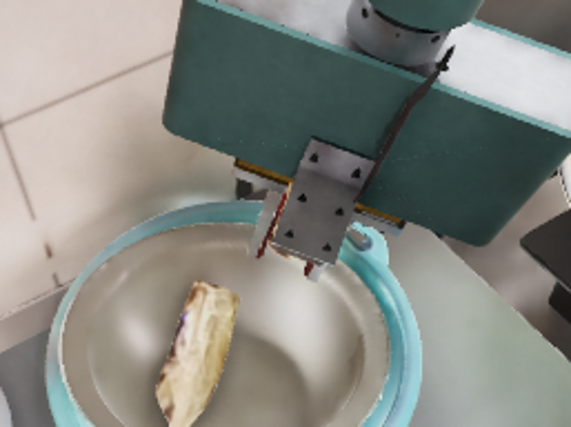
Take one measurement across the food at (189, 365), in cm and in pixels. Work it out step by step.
Real size ≈ 3.5 cm
Edges: (166, 357), (219, 376)
Apparent size = sqrt((219 - 166)^2 + (376 - 357)^2) = 56 px
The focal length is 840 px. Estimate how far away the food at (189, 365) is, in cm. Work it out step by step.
Depth = focal length * real size / apparent size = 840 * 3.5 / 56 = 52.5 cm
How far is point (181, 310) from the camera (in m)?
0.561
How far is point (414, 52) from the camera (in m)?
0.295
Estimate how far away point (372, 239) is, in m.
0.535
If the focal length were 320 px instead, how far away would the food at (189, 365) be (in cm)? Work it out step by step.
Depth = focal length * real size / apparent size = 320 * 3.5 / 56 = 20.0 cm
